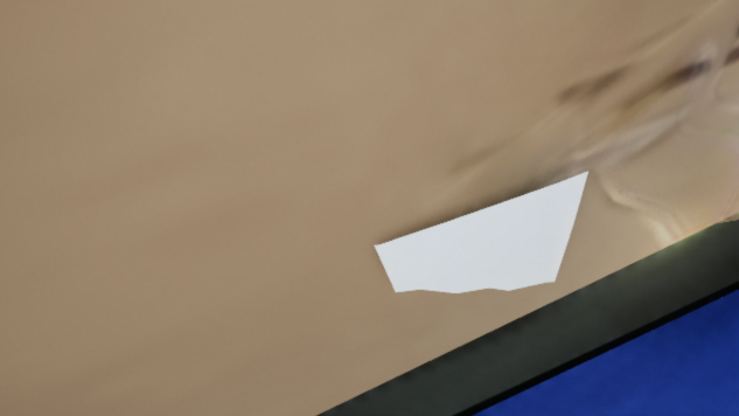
Find the distance between the white flat sheet located at x=486, y=241 and the camera. -> 0.368 m
Could you estimate how far point x=469, y=330 is from the camera? -> 0.411 m
Tell me the distance from the viewpoint to point x=51, y=213. -> 0.257 m
Compute the depth of point x=243, y=348 in camera coordinates. -> 0.338 m
What's the z-distance of point x=710, y=32 from the camera? -> 0.363 m
Tell me how far into the scene point x=2, y=70 sits, measured from the camera. -> 0.224 m
Work out how far point x=633, y=181 is from the camera's viewpoint. -> 0.404 m
